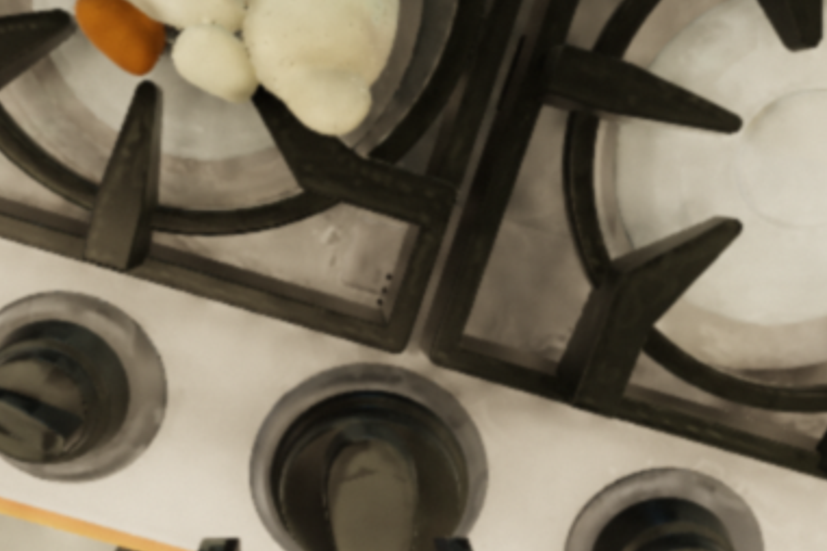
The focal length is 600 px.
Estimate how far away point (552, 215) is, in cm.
14.3
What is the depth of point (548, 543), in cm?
15.7
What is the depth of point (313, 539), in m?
0.14
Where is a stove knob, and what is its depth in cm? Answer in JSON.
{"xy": [361, 476], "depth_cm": 13.3}
